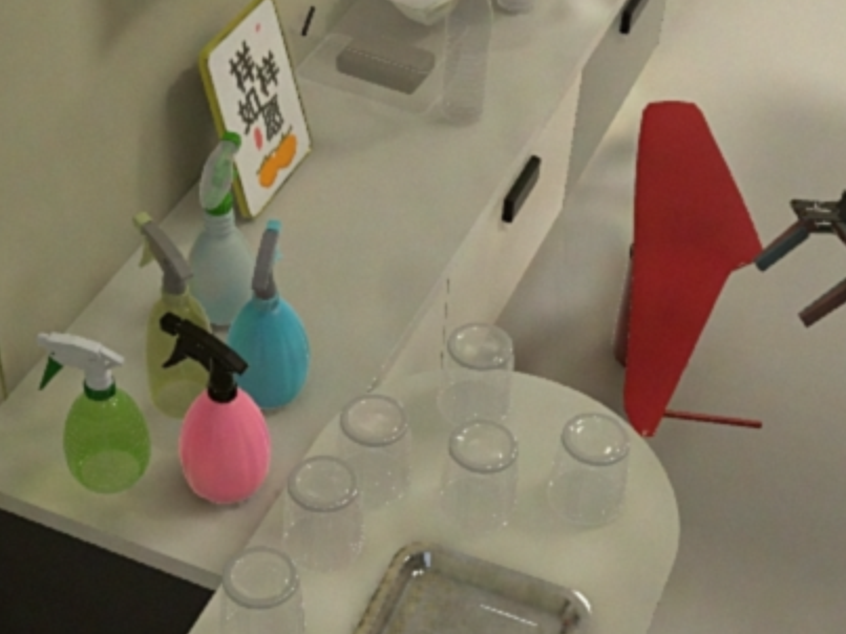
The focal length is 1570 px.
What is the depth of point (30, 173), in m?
1.605
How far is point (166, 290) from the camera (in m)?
1.596
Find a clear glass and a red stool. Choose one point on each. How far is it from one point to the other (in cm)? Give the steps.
Clear glass: pixel (477, 465), depth ≈ 153.9 cm
Red stool: pixel (710, 215), depth ≈ 230.4 cm
Offset across the image ≈ 47.8 cm
Depth offset = 230.4 - 153.9 = 76.5 cm
Straight-line distance = sqrt(offset across the image^2 + depth offset^2) = sqrt(47.8^2 + 76.5^2) = 90.2 cm
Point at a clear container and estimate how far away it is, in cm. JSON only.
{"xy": [389, 70], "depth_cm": 208.6}
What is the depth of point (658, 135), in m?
2.437
